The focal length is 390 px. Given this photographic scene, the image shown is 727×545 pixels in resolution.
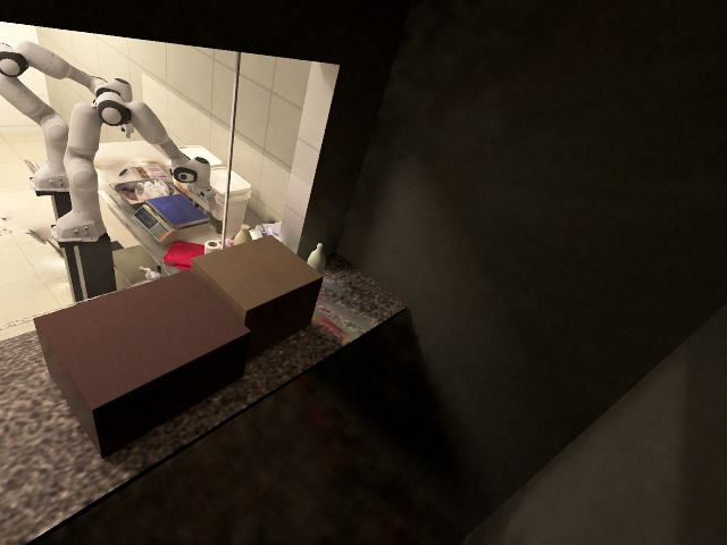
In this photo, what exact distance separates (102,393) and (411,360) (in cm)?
144.6

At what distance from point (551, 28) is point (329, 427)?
2.364 m

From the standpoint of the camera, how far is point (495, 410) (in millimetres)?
1828

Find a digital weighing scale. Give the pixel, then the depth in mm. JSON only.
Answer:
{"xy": [144, 212], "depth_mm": 2265}

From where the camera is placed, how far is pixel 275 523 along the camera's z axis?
2013 millimetres

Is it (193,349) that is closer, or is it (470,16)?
(193,349)

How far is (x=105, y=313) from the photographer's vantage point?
1.146 meters

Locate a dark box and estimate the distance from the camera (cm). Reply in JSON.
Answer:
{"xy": [124, 344], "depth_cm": 108.4}

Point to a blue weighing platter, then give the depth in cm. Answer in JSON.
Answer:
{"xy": [187, 215], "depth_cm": 228.2}

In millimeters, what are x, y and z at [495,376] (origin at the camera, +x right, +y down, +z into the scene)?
(609, 478, 1769)

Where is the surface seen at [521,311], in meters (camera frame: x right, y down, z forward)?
(0.656, 0.163, 1.593)

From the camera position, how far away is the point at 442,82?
1.506 m

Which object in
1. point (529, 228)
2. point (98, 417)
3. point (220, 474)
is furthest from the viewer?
point (220, 474)

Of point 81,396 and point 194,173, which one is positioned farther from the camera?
point 194,173

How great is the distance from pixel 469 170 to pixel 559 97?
1.279ft

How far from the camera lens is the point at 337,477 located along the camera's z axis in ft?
7.518

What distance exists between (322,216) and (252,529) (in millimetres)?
1631

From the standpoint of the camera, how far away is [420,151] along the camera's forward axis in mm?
1656

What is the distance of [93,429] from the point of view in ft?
3.258

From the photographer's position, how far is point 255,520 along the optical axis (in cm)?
200.0

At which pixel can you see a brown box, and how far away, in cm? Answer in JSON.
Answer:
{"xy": [262, 290], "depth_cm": 135.7}
